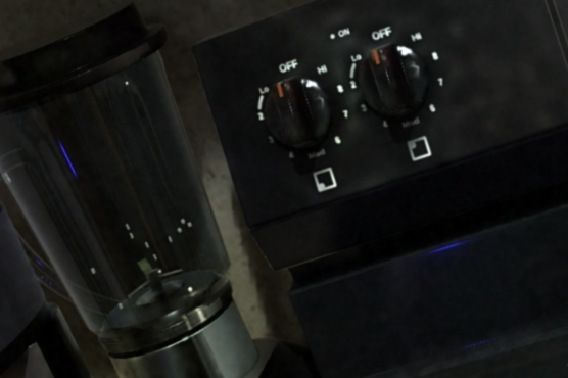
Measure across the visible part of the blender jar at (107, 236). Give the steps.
Physical size ≈ 19.7 cm
Endpoints: (59, 93), (145, 348)
Size in pixels = √((145 − 59)² + (348 − 93)²) = 269 px
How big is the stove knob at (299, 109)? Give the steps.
Physical size ≈ 5.1 cm
Endpoints: (289, 145), (309, 77)
Size in pixels = √((309 − 289)² + (145 − 77)²) = 71 px
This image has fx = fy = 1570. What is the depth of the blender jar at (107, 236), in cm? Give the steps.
Depth = focal length × physical size / size in pixels = 1570 × 19.7 / 269 = 115.0 cm
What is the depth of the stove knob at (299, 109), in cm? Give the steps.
Depth = focal length × physical size / size in pixels = 1570 × 5.1 / 71 = 112.8 cm
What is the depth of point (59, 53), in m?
1.094
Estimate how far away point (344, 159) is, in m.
1.106
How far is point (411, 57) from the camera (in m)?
1.086
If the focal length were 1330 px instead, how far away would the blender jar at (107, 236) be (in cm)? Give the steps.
Depth = focal length × physical size / size in pixels = 1330 × 19.7 / 269 = 97.4 cm
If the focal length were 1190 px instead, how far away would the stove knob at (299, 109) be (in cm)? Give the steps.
Depth = focal length × physical size / size in pixels = 1190 × 5.1 / 71 = 85.5 cm
